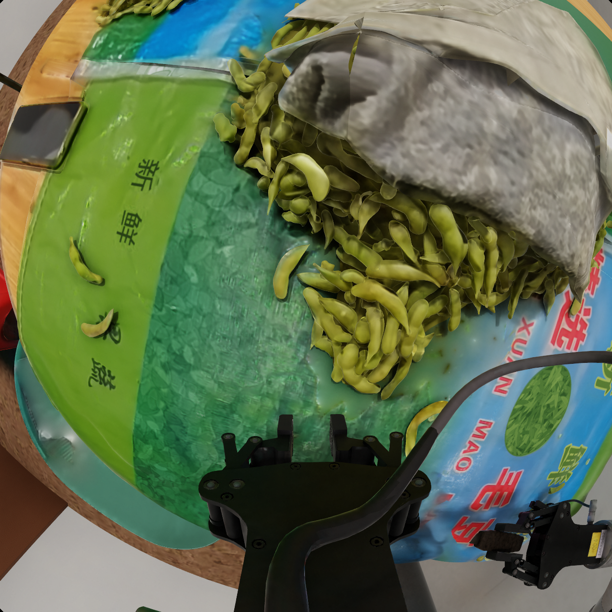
I'm trying to figure out if the spot at pixel x=527, y=75 or the pod at x=91, y=276 is closer to the camera. Which?
Answer:
the spot at pixel x=527, y=75
Compute the depth of the black smartphone at x=57, y=123 in camera coordinates.
Answer:
19.8 cm
Which is more close to camera, the spot at pixel x=372, y=208 or the spot at pixel x=191, y=263?
Answer:
the spot at pixel x=372, y=208
From where this photo was taken, how far away is the spot at pixel x=288, y=270?
Answer:
21.9 cm
Work out how far the spot at pixel x=520, y=284 is from the camera's viewpoint.
Answer:
18.9 cm
Any idea how far the pod at x=91, y=276 is from the black smartphone at x=57, y=123?
Answer:
19.0 cm
